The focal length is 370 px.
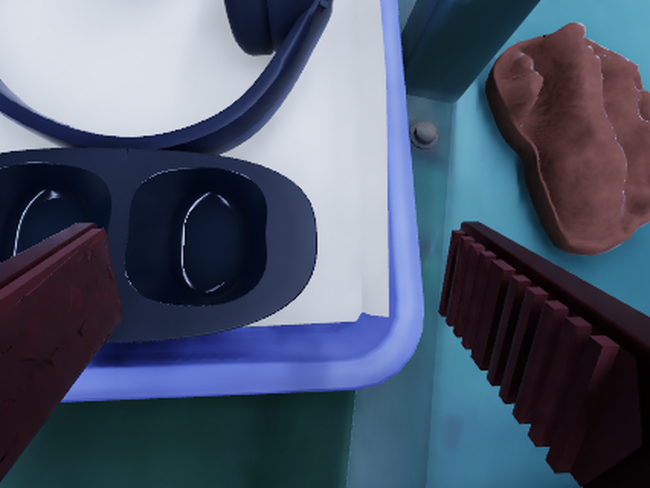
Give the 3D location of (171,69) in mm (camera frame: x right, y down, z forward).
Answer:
(-87, -98, 208)

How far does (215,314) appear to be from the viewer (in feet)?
0.476

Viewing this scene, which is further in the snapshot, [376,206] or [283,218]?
[376,206]

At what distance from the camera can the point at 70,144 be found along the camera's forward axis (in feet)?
0.541

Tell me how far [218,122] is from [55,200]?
82 mm

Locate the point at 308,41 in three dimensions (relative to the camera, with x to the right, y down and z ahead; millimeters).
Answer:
(-8, -99, 184)

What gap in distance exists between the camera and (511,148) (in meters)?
0.233

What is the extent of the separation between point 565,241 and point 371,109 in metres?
0.127

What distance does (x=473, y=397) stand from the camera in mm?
195

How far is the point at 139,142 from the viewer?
162 mm

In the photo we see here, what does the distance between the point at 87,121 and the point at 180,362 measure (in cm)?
14.0

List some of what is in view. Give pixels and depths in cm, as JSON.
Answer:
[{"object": "dark navy headphones", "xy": [275, 3], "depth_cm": 16.8}]

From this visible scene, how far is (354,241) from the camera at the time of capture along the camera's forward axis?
19.3 cm

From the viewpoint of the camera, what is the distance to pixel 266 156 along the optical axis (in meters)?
0.204

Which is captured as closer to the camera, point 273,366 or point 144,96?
point 273,366

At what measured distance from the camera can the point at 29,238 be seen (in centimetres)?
15.9

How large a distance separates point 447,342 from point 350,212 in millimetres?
87

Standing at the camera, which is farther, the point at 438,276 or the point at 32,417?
the point at 438,276
